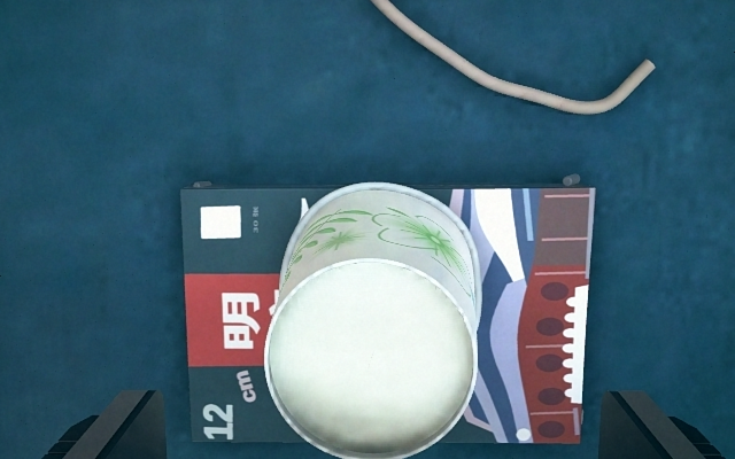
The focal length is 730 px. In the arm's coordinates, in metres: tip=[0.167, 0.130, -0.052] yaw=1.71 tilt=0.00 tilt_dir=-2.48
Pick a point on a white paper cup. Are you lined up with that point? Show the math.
White paper cup: pixel (351, 302)
Spot straight below the gripper: (380, 362)
Gap right in the image: about -0.008 m
Gap up in the image: about 0.015 m
Image right, in the arm's axes = (cos(yaw), sin(yaw)) = (cos(1.71), sin(1.71)) = (-0.139, 0.990)
Image up, in the arm's axes = (-sin(yaw), cos(yaw)) = (-0.990, -0.139)
Move = gap right * image right + gap up * image up = -0.008 * (-0.139, 0.990) + 0.015 * (-0.990, -0.139) = (-0.014, -0.010) m
Goal = tip + move = (0.167, 0.130) + (-0.014, -0.010) = (0.153, 0.120) m
Distance to move = sqrt((-0.014)^2 + (-0.010)^2) = 0.017 m
Lined up (within 0.02 m)? 0.017 < 0.02, so yes
